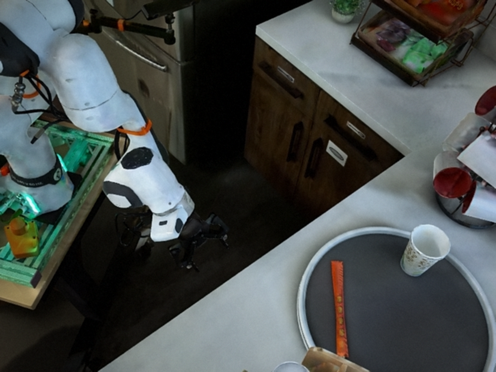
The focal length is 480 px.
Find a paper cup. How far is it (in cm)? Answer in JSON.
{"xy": [431, 243], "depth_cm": 116.1}
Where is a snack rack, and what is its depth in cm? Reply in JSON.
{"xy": [398, 15], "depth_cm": 158.8}
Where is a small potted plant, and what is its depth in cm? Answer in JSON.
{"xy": [341, 8], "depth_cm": 177.1}
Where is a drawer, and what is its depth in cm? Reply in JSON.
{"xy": [363, 141], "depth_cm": 160.8}
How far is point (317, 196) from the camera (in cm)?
202.3
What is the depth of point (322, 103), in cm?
168.6
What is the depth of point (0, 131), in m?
1.04
